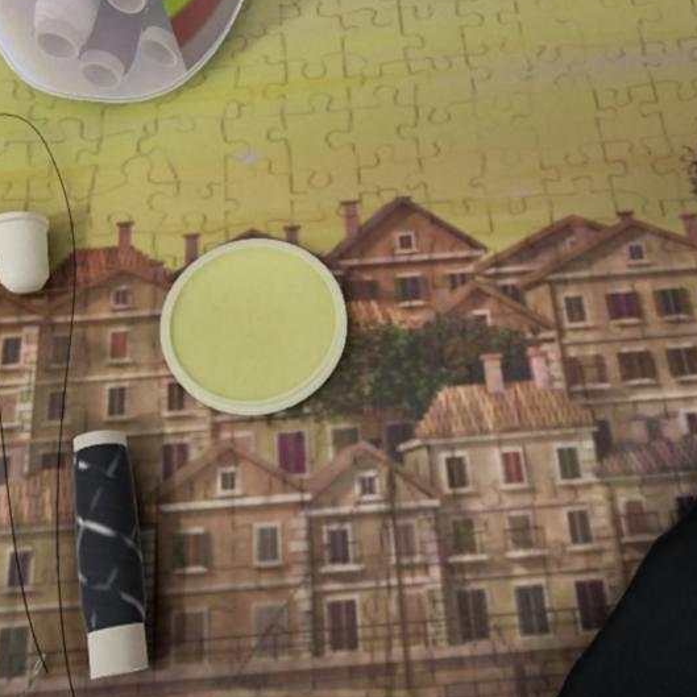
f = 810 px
### Does the camera see point (x=225, y=61) from a shorter distance than the white thimble near (x=20, y=233)? Return a boolean.
false

### Does the camera see point (x=588, y=638) from a shorter distance than point (x=539, y=203)? Return a boolean.
true

### The pale yellow disc near (x=231, y=334) closer than 270 mm to the lens? Return a boolean.
true

### Can you tell how far point (x=224, y=648) is from the camera in millimeters?
185 mm

### Estimate how far from the lens the black thread spool near (x=104, y=488) is. [millimeters]
185 mm

### does the camera sit more than 400 mm from point (x=484, y=211)
Return a boolean.
false

### What depth does the camera see point (x=310, y=337) at in millimeters?
204 mm

